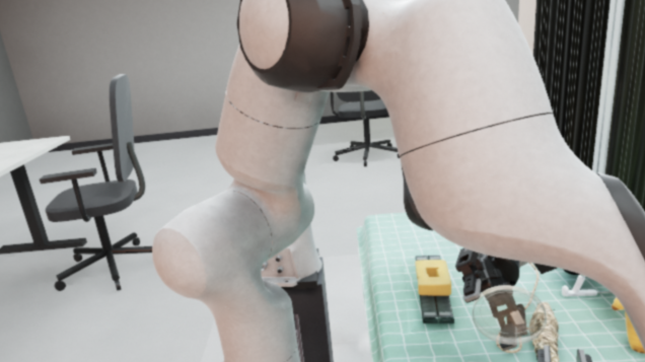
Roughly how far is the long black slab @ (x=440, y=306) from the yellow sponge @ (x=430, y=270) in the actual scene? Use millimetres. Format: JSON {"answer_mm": 113}
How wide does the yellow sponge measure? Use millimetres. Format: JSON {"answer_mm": 68}
